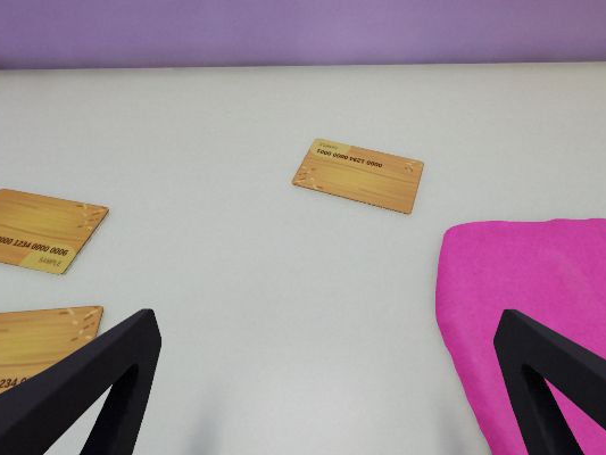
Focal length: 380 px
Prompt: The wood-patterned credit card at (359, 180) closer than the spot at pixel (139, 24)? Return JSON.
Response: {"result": true}

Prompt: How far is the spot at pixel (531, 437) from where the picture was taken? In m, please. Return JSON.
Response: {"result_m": 0.094}

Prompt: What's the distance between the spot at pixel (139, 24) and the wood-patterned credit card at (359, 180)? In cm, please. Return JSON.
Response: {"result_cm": 24.0}

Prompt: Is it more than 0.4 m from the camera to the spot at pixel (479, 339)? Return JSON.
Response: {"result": false}

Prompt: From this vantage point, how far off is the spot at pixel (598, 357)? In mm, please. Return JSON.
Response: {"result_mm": 79}

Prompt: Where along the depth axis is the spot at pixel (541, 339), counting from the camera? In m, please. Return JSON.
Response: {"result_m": 0.089}

